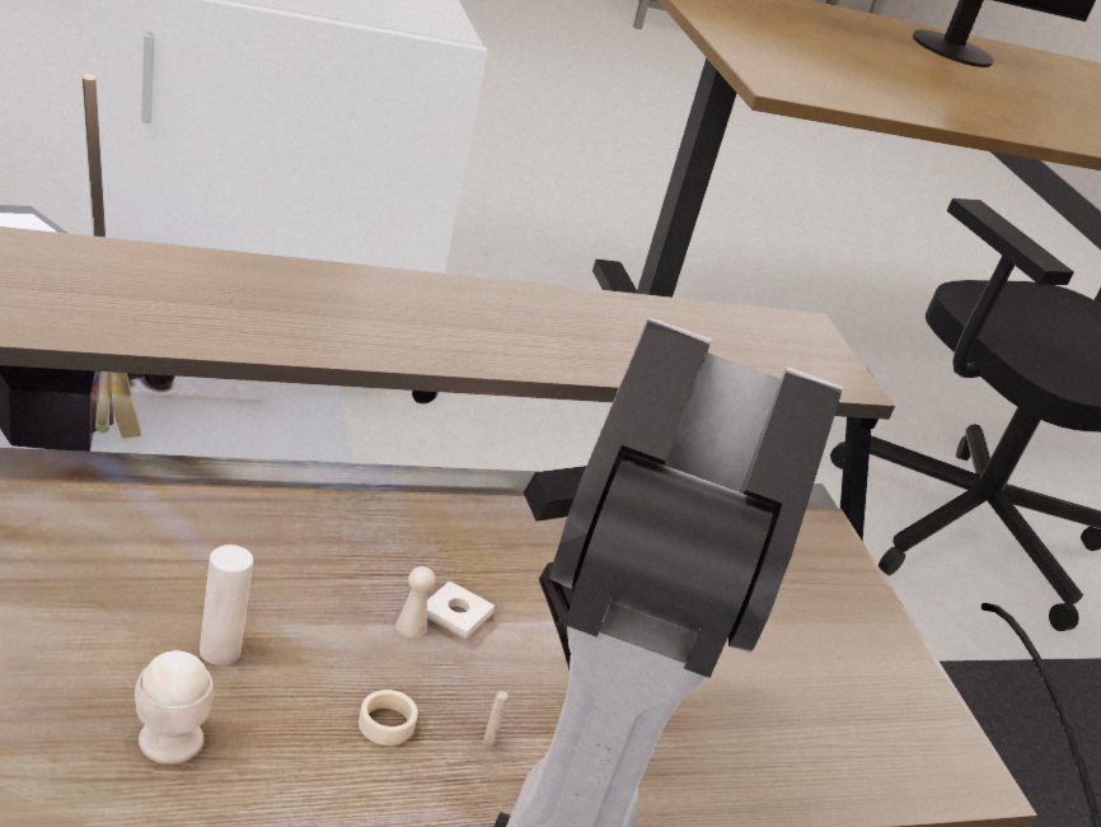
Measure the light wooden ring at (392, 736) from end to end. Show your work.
Physical size: about 4.0 cm
Opposite edges: (360, 712), (415, 723)
Apparent size = sqrt((415 - 360)^2 + (723 - 712)^2) = 56 px
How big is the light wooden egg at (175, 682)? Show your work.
Physical size: about 3.5 cm
Opposite edges: (175, 651), (175, 705)
Apparent size = 705 - 651 = 54 px
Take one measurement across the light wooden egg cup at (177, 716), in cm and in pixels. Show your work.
Physical size: about 4.2 cm
Opposite edges: (137, 713), (205, 719)
Apparent size = sqrt((205 - 137)^2 + (719 - 713)^2) = 68 px
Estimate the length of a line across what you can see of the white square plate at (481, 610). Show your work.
Physical size: about 4.6 cm
Opposite edges: (432, 596), (481, 623)
Apparent size = sqrt((481 - 432)^2 + (623 - 596)^2) = 56 px
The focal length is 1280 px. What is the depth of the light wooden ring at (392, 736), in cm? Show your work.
Distance = focal length * physical size / apparent size = 1280 * 4.0 / 56 = 91.4 cm
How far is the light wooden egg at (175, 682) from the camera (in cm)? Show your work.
Distance = focal length * physical size / apparent size = 1280 * 3.5 / 54 = 83.0 cm
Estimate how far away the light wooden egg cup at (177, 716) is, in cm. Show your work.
Distance = focal length * physical size / apparent size = 1280 * 4.2 / 68 = 79.1 cm
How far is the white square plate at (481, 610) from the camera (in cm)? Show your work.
Distance = focal length * physical size / apparent size = 1280 * 4.6 / 56 = 105.1 cm
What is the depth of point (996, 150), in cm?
254.4
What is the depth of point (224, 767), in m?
0.86
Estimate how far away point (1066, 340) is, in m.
2.48
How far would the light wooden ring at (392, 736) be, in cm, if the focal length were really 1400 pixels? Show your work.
Distance = focal length * physical size / apparent size = 1400 * 4.0 / 56 = 100.0 cm
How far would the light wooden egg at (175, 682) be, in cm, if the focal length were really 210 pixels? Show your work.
Distance = focal length * physical size / apparent size = 210 * 3.5 / 54 = 13.6 cm
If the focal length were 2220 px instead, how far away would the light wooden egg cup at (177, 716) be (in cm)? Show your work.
Distance = focal length * physical size / apparent size = 2220 * 4.2 / 68 = 137.1 cm
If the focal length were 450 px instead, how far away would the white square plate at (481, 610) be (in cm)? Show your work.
Distance = focal length * physical size / apparent size = 450 * 4.6 / 56 = 37.0 cm
